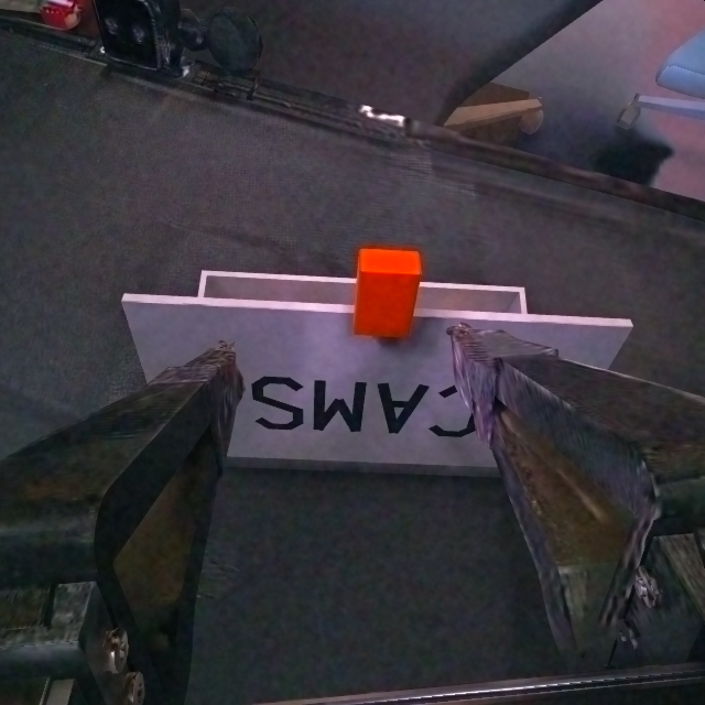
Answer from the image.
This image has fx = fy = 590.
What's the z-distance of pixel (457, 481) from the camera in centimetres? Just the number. 29.9
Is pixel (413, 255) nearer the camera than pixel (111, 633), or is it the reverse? pixel (111, 633)
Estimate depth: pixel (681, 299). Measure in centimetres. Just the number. 35.1
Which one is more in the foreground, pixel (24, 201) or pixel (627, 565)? pixel (627, 565)
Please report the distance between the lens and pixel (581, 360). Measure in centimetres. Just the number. 20.8
